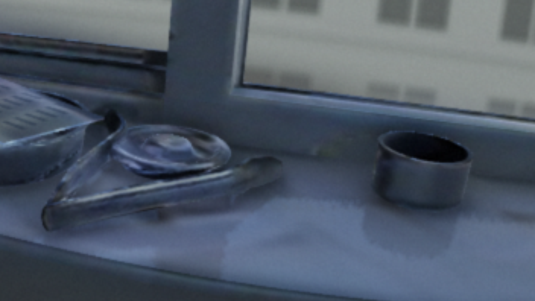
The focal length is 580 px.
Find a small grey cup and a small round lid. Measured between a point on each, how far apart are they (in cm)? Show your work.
Small grey cup: at (444, 175), depth ≈ 32.3 cm
Small round lid: at (184, 146), depth ≈ 36.8 cm
Offset in the image plane ≈ 15.6 cm
Depth offset = 36.8 - 32.3 = 4.5 cm
Distance = sqrt(offset in the image plane^2 + depth offset^2) = sqrt(15.6^2 + 4.5^2) = 16.2 cm
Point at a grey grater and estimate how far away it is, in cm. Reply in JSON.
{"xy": [8, 117], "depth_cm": 33.1}
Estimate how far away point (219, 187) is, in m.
0.318
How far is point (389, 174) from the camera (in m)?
0.339
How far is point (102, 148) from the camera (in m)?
0.348
